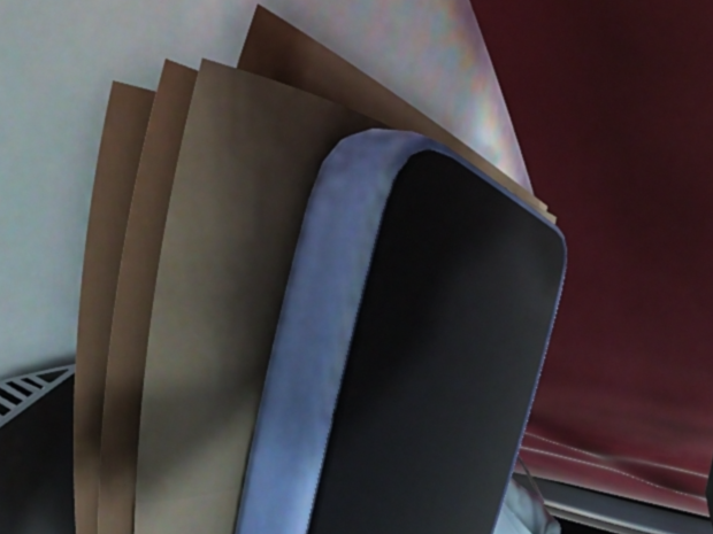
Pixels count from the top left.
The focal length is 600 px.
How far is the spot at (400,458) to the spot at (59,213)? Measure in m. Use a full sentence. The spot at (59,213) lies at a distance from the spot at (400,458) of about 0.066 meters.
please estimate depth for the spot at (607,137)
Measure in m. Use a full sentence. The camera is separated from the spot at (607,137) by 0.442 meters.
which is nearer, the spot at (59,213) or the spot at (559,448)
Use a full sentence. Comparing how far the spot at (59,213) and the spot at (559,448) are from the camera, the nearer is the spot at (59,213).
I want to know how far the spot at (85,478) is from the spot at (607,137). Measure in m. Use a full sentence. The actual distance between the spot at (85,478) and the spot at (607,137) is close to 0.460 meters.
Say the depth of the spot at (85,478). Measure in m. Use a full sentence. The spot at (85,478) sits 0.071 meters from the camera.
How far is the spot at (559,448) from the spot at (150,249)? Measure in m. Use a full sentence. Measured point to point, the spot at (559,448) and the spot at (150,249) are 1.117 meters apart.
